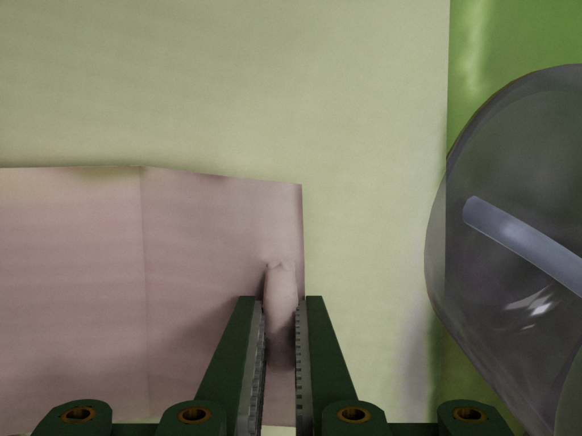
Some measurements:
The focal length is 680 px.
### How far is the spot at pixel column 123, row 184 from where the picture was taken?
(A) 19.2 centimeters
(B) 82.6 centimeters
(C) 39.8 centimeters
A

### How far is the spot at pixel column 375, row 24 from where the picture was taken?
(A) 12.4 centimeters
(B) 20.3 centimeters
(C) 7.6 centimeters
B

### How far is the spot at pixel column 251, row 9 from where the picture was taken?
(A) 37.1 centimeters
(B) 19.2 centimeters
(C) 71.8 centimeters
B

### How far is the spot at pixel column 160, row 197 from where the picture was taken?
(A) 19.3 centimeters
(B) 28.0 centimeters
A

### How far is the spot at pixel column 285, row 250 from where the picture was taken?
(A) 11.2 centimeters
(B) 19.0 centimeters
B

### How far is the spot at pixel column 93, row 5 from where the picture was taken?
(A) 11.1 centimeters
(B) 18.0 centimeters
B

